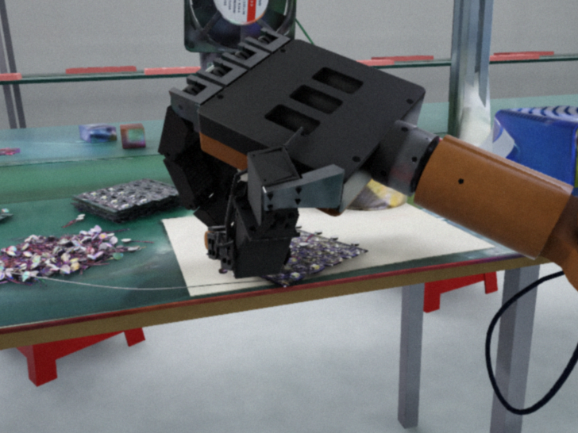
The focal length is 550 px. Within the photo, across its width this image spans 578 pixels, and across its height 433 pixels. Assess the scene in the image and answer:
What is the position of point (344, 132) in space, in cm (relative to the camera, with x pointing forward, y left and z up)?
(36.6, -3.7, 5.6)

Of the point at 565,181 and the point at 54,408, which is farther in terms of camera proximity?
the point at 54,408

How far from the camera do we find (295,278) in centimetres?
45.0

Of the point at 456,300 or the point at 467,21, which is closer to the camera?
the point at 467,21

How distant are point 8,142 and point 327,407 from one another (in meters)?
1.048

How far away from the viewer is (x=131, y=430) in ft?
4.819

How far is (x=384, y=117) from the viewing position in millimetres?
379

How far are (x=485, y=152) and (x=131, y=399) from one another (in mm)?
1491

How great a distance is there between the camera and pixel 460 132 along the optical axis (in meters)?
0.807

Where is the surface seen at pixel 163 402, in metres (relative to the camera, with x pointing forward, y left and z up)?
(1.579, 0.356, -0.530)

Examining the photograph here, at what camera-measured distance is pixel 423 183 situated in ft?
1.142

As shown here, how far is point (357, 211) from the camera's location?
63.4cm

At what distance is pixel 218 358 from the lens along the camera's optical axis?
1.788m

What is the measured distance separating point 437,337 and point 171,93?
167.3 cm

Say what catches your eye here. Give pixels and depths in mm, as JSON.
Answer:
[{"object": "black cord", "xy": [542, 279], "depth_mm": 518}]

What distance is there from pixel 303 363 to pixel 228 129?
4.851 feet

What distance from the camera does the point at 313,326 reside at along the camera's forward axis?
1973mm

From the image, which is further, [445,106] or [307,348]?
[307,348]
